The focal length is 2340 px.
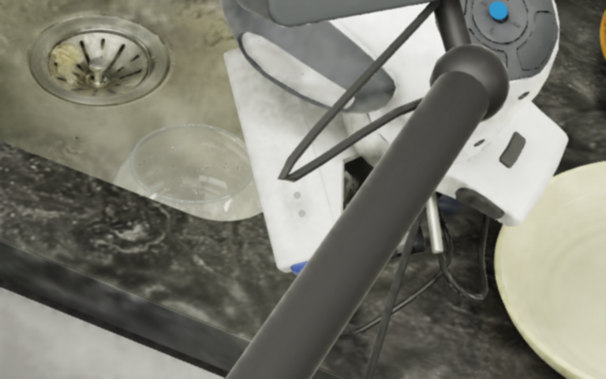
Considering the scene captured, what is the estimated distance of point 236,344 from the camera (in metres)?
1.510

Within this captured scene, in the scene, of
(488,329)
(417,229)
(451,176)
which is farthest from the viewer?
(488,329)

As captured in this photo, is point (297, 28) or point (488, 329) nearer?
point (297, 28)

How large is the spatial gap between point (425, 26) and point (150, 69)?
755 millimetres

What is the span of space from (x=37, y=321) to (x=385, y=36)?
1.554 feet

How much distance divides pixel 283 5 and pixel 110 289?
2.033 feet

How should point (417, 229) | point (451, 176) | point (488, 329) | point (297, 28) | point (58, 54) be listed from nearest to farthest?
point (417, 229), point (297, 28), point (451, 176), point (488, 329), point (58, 54)

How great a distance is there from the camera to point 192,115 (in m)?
1.885

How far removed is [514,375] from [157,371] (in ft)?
0.808

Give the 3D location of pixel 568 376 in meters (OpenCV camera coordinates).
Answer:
(0.166, 0.117, 1.465)

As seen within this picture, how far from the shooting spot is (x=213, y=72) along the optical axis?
1.927 metres

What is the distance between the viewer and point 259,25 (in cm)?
123.6

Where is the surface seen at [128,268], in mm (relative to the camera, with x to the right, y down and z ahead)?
(-115, 52, 1543)

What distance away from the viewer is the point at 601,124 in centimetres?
168.2

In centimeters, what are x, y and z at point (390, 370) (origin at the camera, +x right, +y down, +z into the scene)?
(5.6, 11.6, 149.2)

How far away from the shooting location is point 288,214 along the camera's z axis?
1343 mm

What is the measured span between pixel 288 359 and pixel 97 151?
1.045 metres

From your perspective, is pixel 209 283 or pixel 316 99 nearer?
pixel 316 99

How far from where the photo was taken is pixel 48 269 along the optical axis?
5.081 ft

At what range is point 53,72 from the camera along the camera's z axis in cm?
192.8

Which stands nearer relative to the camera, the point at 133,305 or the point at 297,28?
the point at 297,28

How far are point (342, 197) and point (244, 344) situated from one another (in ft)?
0.628

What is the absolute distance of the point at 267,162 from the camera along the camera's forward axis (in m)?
1.351
